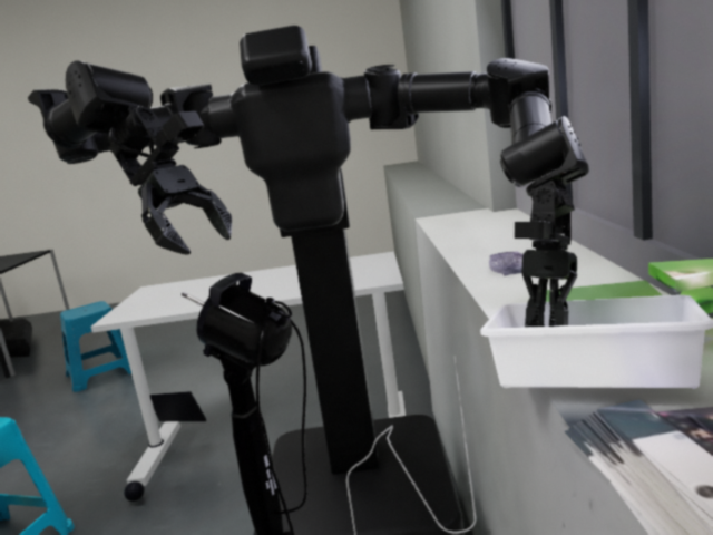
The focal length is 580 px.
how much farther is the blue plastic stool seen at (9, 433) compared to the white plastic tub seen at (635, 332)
Around 1.28 m.
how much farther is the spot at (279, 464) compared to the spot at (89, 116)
Around 0.97 m.
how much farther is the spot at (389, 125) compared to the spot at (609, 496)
Around 0.69 m.
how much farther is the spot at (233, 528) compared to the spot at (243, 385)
Around 1.11 m.
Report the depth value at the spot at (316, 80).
Around 1.32 m.
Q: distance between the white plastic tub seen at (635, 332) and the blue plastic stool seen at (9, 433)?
Around 2.13 m.
